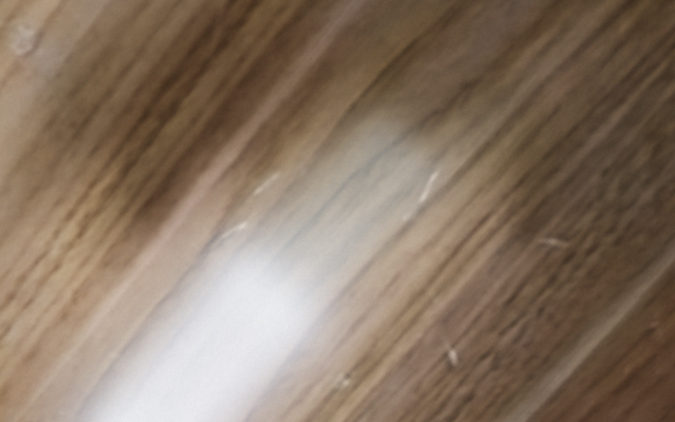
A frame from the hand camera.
Q: Work out how far the spot at (x=367, y=346) is from the camera's viewpoint. Answer in cm. Round it. Number only.
A: 23
Q: In this photo, does the spot at (x=105, y=394) lie less than 50 cm from the point the shot was taken from? Write 1 for yes and 0 for no.
A: 1
Q: what is distance of the spot at (x=511, y=382) to the camera
Answer in cm. Round it. Number only.
A: 23
Q: Where along the depth axis is the spot at (x=288, y=175), counting from the camera in cm? Round it. Number only.
A: 22
Q: Work out how far the spot at (x=262, y=65) is from the camera's viewpoint. Answer in cm. Round it. Number only.
A: 22
Q: Work out how far the spot at (x=271, y=214) is from the camera's viewpoint. Answer in cm. Round it. Number only.
A: 22
Q: Is it more than 15 cm from the camera to the spot at (x=248, y=348)? Write 1 for yes and 0 for no.
A: 1
